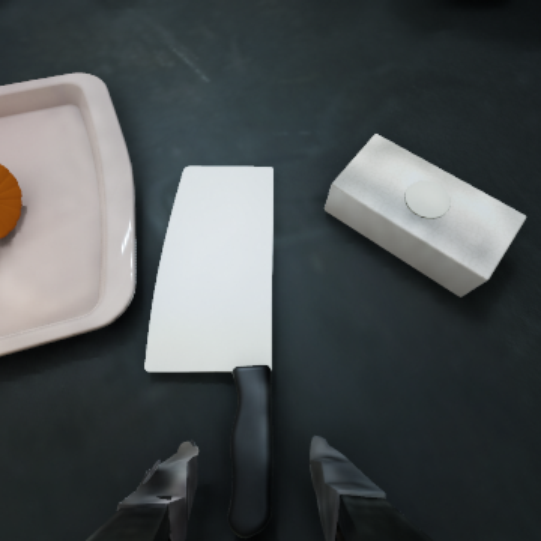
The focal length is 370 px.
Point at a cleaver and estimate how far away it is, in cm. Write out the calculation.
Position in the image: (209, 332)
Edge pixels: (146, 352), (272, 352)
Size in the image = 272 - 146 = 126 px
Physical size ~ 5.1 cm
Depth = focal length * physical size / size in the image = 370 * 5.1 / 126 = 15.0 cm
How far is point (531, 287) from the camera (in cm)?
16.1
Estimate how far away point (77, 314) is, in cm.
15.9
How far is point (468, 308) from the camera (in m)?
0.16
